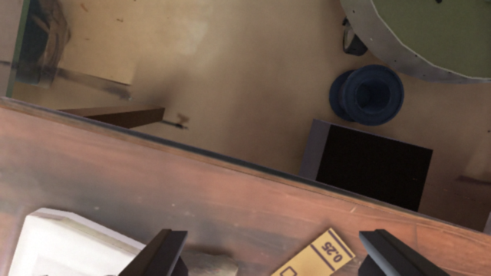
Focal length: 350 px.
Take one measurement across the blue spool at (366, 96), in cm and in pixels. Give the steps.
Actual size: about 14.8 cm
Edge pixels: (366, 65), (366, 125)
Size in the image = 125 - 65 = 60 px
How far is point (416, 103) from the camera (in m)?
1.026
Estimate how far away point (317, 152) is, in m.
0.860
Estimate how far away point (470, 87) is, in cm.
101.7
